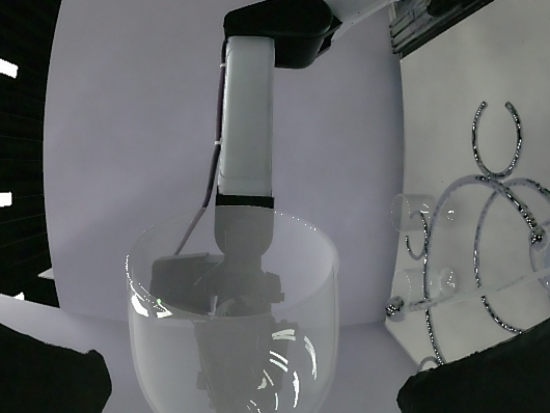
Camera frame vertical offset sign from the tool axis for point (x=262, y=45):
Up
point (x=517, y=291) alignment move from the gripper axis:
Right 38 centimeters / down 10 centimeters
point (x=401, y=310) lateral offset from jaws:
Right 8 centimeters
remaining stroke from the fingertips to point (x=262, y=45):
23 centimeters
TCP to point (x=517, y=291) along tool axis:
20 centimeters
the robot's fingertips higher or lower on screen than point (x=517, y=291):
Lower
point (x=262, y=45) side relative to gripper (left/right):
Right
